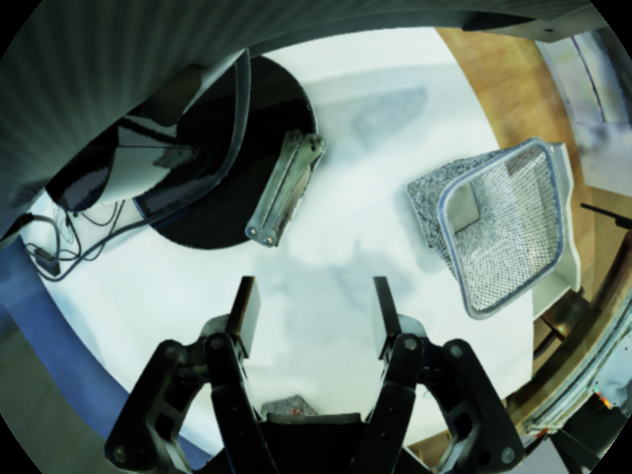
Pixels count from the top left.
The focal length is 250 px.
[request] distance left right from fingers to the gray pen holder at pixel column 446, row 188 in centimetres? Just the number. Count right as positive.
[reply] +6.7
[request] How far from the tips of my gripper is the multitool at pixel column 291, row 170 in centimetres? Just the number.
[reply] 9.4
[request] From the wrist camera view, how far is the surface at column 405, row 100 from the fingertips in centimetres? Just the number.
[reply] 18.1
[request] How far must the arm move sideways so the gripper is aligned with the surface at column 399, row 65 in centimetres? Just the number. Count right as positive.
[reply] +7.8
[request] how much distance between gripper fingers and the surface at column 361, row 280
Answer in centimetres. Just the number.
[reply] 12.7
